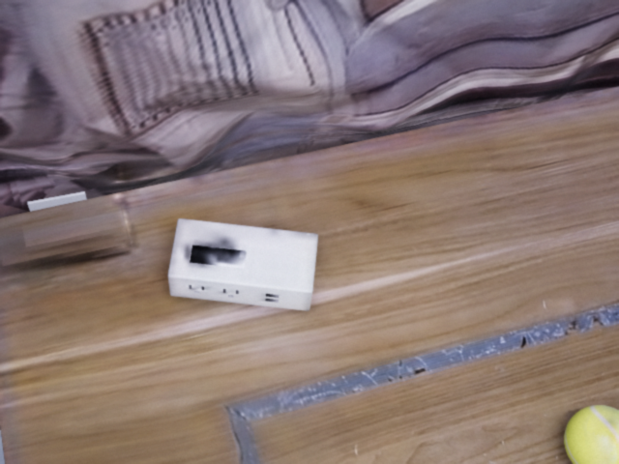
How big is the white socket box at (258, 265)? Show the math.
Real size ≈ 14.1 cm
Opposite edges: (171, 256), (314, 272)
Apparent size = √((314 - 171)² + (272 - 256)²) = 144 px
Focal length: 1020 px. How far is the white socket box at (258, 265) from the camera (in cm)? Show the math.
Depth = focal length · real size / apparent size = 1020 · 14.1 / 144 = 99.9 cm
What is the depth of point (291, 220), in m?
1.078
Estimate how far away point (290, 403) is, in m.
0.980
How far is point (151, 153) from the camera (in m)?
1.010
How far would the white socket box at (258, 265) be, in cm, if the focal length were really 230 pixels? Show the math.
Depth = focal length · real size / apparent size = 230 · 14.1 / 144 = 22.5 cm
